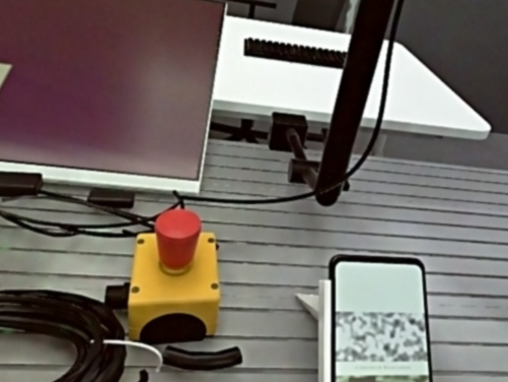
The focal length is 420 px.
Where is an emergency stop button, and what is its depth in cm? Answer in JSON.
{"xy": [177, 260], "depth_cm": 34.2}
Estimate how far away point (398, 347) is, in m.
0.322
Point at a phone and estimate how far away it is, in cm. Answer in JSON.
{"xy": [392, 334], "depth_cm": 32.4}
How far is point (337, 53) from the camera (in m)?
1.262
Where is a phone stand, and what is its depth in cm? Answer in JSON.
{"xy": [316, 305], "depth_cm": 38.4}
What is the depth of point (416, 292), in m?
0.338
